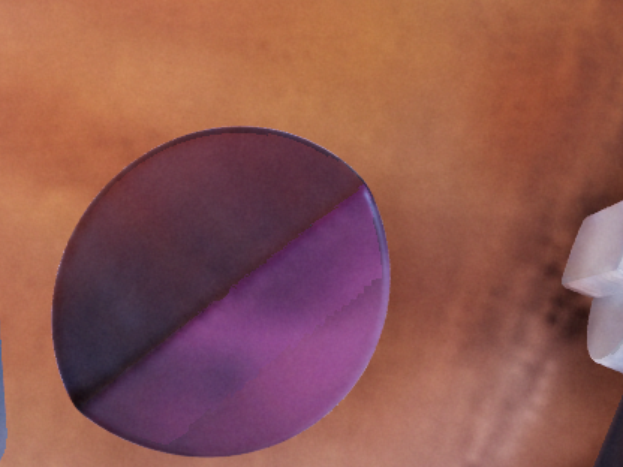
**Question:** How far forward of the tool tip is the point at <414, 41>, along the tool axis? (Unit: millimeters)
**Answer:** 88

**Question:** How far should I advance the hand so its fingertips are level with the point at <68, 322>? (Unit: millimeters)
**Answer:** 5

**Question:** What planar nudge makes the fingers point straight at the point at <68, 322>? (Unit: millimeters) Count right and down as positive.
**Answer:** [-21, -2]

